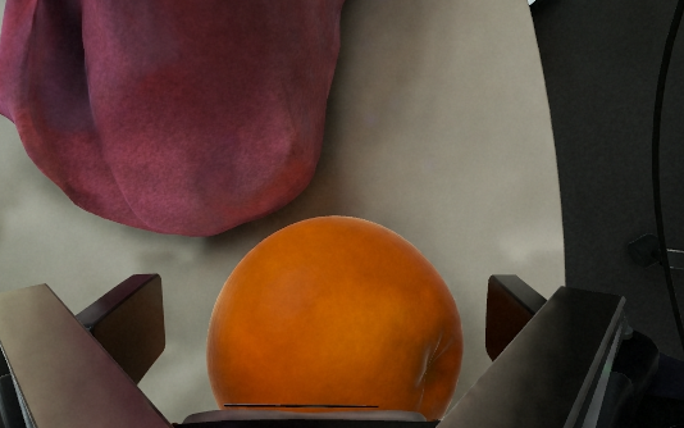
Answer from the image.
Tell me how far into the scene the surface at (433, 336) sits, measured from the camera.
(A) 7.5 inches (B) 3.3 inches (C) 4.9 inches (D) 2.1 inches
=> C
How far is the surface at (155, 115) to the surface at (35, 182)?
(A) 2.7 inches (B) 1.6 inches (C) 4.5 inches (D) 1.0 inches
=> A
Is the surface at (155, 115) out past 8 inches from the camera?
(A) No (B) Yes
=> A
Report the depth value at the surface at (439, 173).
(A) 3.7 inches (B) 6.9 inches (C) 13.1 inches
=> B
